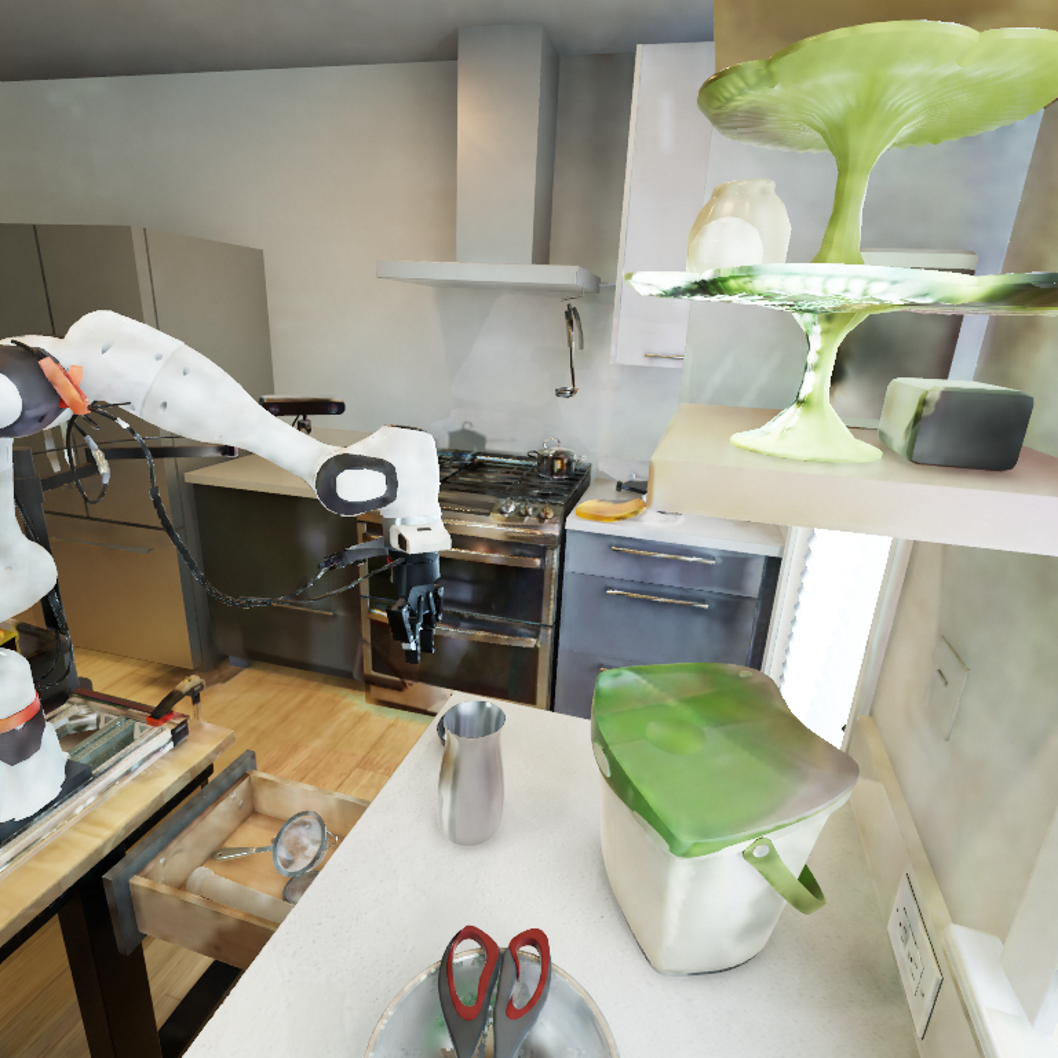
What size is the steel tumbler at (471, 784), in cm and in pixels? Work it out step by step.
Real size ≈ 17.0 cm
Edges: (471, 701), (471, 845)
Size in the image = 845 − 701 = 144 px
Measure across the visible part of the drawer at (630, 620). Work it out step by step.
Real size ≈ 64.5 cm
Edges: (560, 610), (750, 637)
Size in the image = √((750 − 560)² + (637 − 610)²) = 192 px
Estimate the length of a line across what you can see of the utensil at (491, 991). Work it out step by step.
Real size ≈ 9.2 cm
Edges: (438, 991), (549, 991)
Size in the image = 549 − 438 = 111 px
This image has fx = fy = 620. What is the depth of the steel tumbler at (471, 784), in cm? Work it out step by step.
Distance = focal length × real size / size in the image = 620 × 17.0 / 144 = 73.2 cm
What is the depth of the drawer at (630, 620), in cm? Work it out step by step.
Distance = focal length × real size / size in the image = 620 × 64.5 / 192 = 208.3 cm
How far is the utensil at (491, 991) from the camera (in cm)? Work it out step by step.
Distance = focal length × real size / size in the image = 620 × 9.2 / 111 = 51.4 cm
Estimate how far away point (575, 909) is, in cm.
68.9
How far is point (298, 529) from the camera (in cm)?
239.3
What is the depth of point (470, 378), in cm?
269.8
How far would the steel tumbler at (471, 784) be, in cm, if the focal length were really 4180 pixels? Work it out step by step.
Distance = focal length × real size / size in the image = 4180 × 17.0 / 144 = 493.5 cm
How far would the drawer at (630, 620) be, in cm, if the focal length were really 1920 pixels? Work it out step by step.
Distance = focal length × real size / size in the image = 1920 × 64.5 / 192 = 645.0 cm
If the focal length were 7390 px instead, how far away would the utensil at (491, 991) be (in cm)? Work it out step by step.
Distance = focal length × real size / size in the image = 7390 × 9.2 / 111 = 612.5 cm
